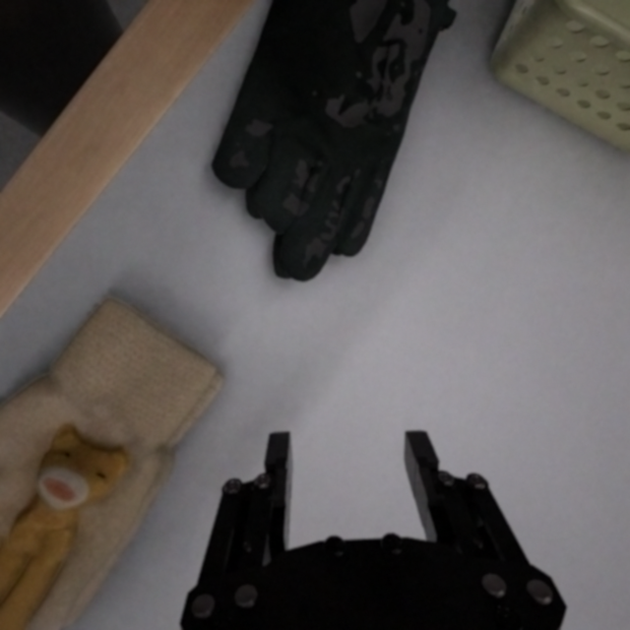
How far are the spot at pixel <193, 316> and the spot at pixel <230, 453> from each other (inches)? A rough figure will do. Roughly 4 inches
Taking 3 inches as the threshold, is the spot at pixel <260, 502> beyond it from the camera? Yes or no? Yes
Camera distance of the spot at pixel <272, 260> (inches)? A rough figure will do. Roughly 11 inches
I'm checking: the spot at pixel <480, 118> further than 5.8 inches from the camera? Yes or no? Yes
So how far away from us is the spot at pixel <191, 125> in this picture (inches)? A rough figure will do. Roughly 10 inches
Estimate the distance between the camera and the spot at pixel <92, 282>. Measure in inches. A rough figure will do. Roughly 10 inches
